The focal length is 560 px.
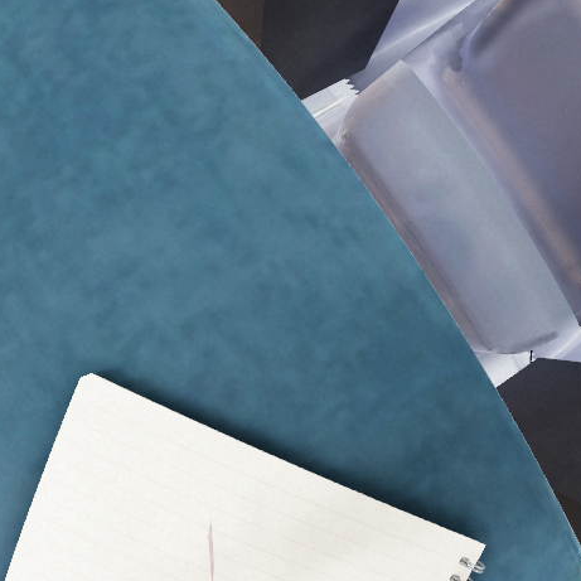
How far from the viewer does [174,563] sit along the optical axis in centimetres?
20.0

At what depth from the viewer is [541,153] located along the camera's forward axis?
352 mm

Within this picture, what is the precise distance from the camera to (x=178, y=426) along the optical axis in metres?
0.204

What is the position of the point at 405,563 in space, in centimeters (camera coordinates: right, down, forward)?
(4.9, 11.1, 20.9)

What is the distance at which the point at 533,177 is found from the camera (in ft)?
1.236

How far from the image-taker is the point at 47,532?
0.196m

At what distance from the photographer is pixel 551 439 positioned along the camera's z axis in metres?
0.386

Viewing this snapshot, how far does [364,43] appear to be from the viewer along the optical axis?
0.503 metres

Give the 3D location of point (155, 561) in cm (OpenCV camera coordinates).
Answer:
(-5.2, 10.7, 20.0)

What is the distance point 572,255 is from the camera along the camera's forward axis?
15.14 inches

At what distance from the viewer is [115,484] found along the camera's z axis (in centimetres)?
20.0
